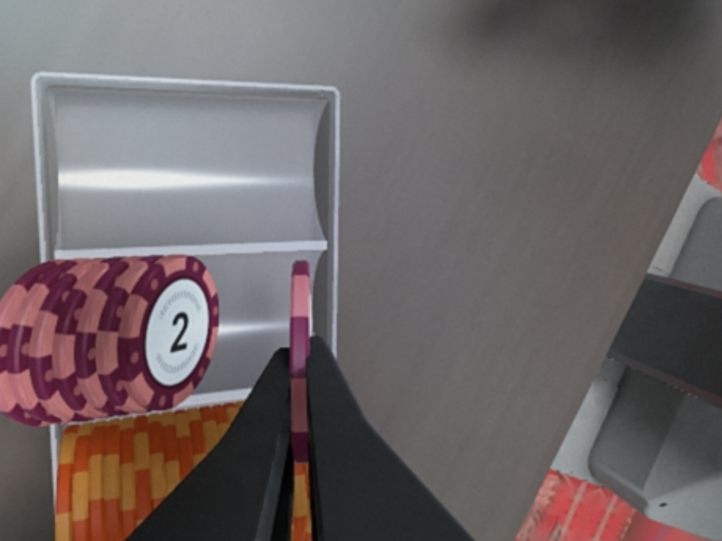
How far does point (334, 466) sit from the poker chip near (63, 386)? 8.5 cm.
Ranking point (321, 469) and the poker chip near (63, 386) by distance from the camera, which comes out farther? The poker chip near (63, 386).
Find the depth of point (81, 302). 12.7 cm.
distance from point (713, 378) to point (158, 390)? 66.7 cm.
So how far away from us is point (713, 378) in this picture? 64.6 cm.
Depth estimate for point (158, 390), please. 14.1 cm.
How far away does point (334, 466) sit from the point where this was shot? 6.7 cm.
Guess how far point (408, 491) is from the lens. 6.3 cm.
